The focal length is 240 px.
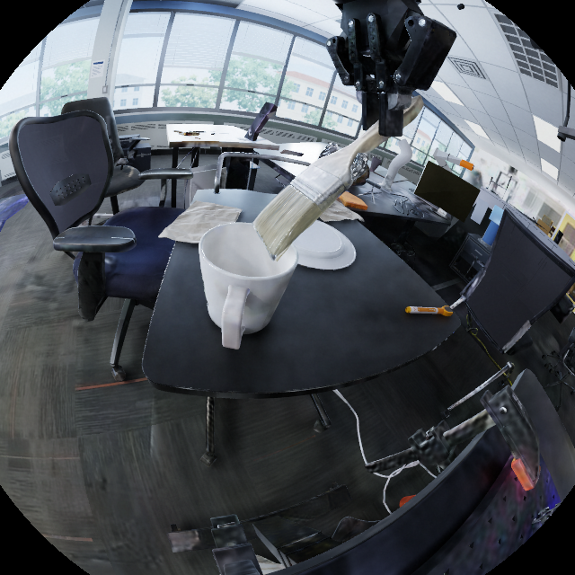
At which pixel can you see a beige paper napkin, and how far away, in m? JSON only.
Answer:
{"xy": [199, 213], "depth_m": 0.422}

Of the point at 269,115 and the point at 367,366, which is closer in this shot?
the point at 367,366

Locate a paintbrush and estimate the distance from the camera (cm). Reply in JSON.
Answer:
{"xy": [302, 210], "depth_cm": 16.8}

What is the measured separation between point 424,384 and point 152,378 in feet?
4.347

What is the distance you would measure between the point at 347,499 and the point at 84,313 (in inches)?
41.76

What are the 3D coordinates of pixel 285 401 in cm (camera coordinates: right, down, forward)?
(-0.9, 45.8, 89.4)

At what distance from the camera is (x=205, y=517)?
0.482 m

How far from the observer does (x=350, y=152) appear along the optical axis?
16.5cm

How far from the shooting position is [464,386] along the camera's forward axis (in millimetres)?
1108

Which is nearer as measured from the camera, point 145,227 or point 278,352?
point 278,352

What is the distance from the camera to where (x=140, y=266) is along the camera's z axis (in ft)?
2.019

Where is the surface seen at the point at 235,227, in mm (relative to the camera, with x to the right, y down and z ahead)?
(-56, -64, 249)

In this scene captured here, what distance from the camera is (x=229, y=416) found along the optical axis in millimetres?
792

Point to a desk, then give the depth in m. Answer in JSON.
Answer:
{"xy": [176, 141], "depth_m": 0.788}

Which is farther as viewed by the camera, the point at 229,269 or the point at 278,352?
the point at 229,269

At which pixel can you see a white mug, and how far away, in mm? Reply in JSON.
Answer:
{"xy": [239, 287], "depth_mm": 191}

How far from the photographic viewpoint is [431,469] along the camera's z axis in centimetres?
71.7

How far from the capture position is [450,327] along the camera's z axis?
13.72 inches

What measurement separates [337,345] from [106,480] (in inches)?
35.75

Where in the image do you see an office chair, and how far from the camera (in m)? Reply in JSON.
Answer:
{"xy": [494, 291], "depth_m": 0.813}

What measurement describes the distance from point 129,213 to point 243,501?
116.9 centimetres

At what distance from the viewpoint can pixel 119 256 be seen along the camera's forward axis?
62.1 centimetres
